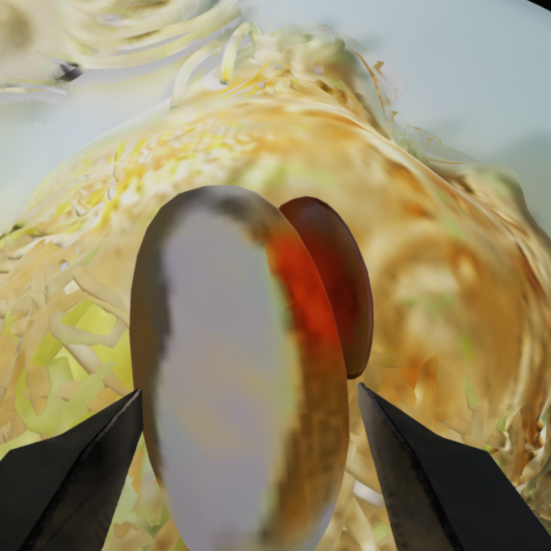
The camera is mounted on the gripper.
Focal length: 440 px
> Estimate, in the real 3D scene, the distance from point (x=363, y=222) to point (x=303, y=69).
~11.0 centimetres
> Estimate the depth separation of point (x=198, y=21) relative to point (x=284, y=550).
~12.8 centimetres
> Which is closer to the camera if you compare point (x=239, y=235) and point (x=134, y=164)?
Point (x=239, y=235)
> closer one? point (x=536, y=313) / point (x=363, y=222)
Point (x=363, y=222)
> What's the z-distance of point (x=303, y=69) from the camera?
~19.9 centimetres
> If I drew a straight line from point (x=239, y=235) to point (x=284, y=550), how long would it be?
~6.1 centimetres
